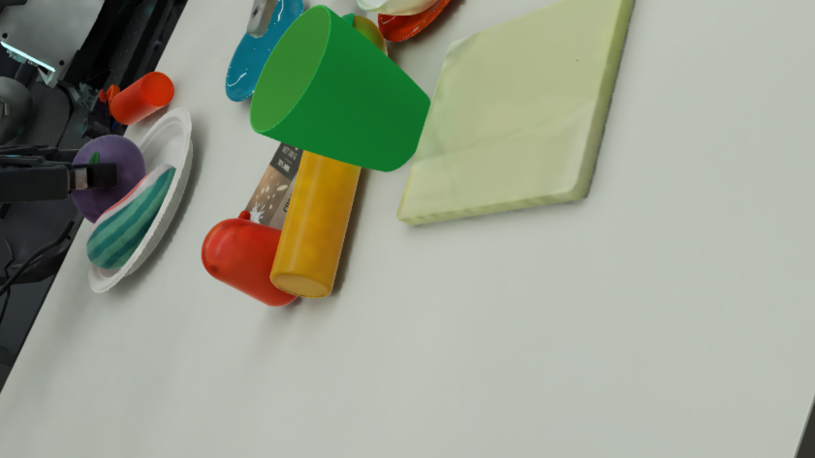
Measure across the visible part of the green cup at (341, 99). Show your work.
Real size ~ 6.8 cm
Edge pixels: (322, 155), (364, 37)
Apparent size = sqrt((364 - 322)**2 + (155 - 37)**2) = 125 px
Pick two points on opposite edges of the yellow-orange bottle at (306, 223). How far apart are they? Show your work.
Real size ~ 3.5 cm
Edge pixels: (285, 218), (344, 234)
Apparent size = sqrt((344 - 285)**2 + (234 - 218)**2) = 61 px
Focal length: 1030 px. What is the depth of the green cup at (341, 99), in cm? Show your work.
Depth = focal length * real size / apparent size = 1030 * 6.8 / 125 = 56.0 cm
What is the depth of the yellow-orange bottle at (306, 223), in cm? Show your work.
Depth = focal length * real size / apparent size = 1030 * 3.5 / 61 = 59.1 cm
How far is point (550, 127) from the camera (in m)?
0.461
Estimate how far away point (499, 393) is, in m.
0.424
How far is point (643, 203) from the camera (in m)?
0.403
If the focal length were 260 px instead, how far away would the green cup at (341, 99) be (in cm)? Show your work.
Depth = focal length * real size / apparent size = 260 * 6.8 / 125 = 14.1 cm
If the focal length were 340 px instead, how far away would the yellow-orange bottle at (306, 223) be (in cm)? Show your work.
Depth = focal length * real size / apparent size = 340 * 3.5 / 61 = 19.5 cm
